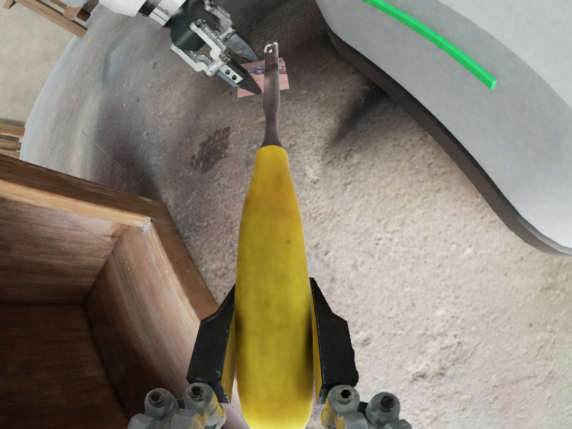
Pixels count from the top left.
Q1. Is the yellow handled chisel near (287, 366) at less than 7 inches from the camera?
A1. Yep

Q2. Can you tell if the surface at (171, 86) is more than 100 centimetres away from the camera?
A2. Nope

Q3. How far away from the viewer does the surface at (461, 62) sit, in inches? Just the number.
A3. 5.7

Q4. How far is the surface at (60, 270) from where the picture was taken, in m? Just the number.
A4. 0.445

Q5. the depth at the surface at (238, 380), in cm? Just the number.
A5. 9.1

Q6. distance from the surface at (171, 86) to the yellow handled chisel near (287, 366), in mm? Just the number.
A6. 725

